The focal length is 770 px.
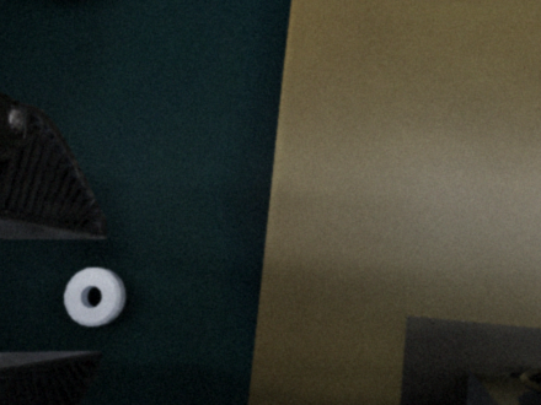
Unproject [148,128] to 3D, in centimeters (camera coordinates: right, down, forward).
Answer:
(-3.5, -2.2, 22.6)

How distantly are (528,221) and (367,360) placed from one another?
5.7 cm

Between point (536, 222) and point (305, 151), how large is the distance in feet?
0.21

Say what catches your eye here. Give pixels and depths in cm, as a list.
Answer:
- small white ring (98, 276): 21.8 cm

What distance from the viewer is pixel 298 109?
216 mm

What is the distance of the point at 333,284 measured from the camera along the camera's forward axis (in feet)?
0.69

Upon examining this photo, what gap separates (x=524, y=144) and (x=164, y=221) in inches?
4.03

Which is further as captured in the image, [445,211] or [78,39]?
[78,39]

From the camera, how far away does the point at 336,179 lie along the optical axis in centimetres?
21.2

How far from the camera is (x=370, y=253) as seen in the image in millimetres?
208

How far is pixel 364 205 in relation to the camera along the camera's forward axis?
0.689 feet

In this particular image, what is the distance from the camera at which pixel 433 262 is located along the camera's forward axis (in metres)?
0.20

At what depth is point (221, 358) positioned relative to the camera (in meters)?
0.21

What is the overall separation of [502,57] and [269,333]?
99 mm

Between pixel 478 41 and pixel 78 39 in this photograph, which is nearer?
pixel 478 41

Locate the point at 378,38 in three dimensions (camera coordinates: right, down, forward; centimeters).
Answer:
(3.0, -4.6, 21.5)

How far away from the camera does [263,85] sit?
0.728 ft
